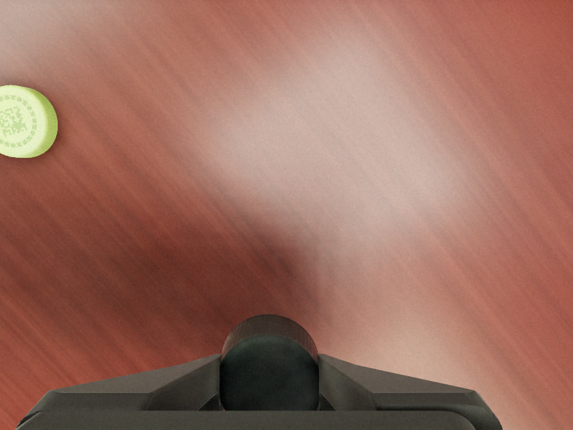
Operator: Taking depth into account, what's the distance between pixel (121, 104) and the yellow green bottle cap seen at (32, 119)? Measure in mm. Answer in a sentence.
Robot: Measured in 3D, the distance from pixel (121, 104) to the yellow green bottle cap seen at (32, 119) is 37 mm.
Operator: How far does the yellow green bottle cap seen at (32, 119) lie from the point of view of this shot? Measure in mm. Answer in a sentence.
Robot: The range from the camera to the yellow green bottle cap seen at (32, 119) is 195 mm.
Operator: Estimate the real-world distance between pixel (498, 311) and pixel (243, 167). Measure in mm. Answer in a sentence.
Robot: The segment joining pixel (498, 311) and pixel (243, 167) has a length of 141 mm.
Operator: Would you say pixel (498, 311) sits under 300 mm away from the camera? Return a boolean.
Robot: True
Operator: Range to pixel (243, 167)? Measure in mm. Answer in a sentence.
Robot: From the look of it, pixel (243, 167) is 210 mm from the camera.
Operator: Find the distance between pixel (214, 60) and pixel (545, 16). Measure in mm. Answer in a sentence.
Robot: Pixel (545, 16) lies at a distance from pixel (214, 60) of about 146 mm.
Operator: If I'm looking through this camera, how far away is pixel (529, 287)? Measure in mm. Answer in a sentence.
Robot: The depth of pixel (529, 287) is 222 mm.
